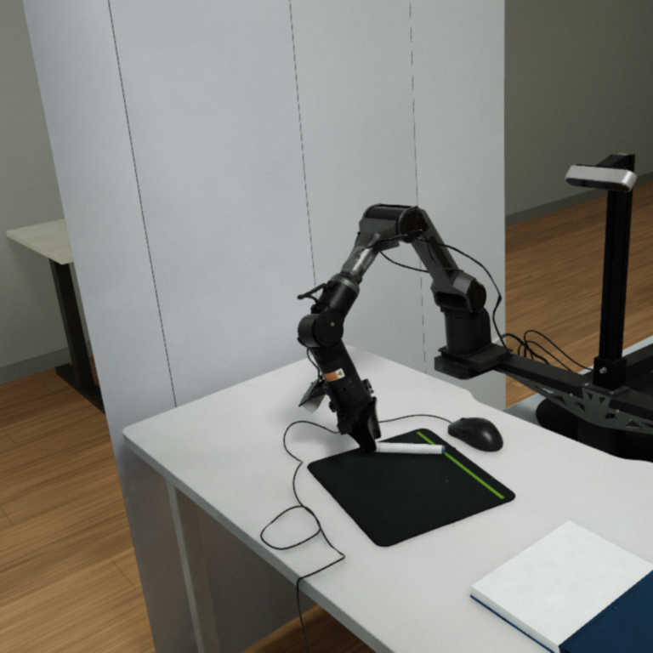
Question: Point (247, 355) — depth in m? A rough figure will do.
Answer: It's 1.8 m away.

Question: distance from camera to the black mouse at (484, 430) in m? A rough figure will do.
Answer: Depth: 1.4 m.

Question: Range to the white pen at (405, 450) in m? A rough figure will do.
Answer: Roughly 1.4 m from the viewpoint.

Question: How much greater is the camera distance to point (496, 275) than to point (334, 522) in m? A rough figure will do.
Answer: by 1.2 m

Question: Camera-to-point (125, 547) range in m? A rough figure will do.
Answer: 2.4 m from the camera.

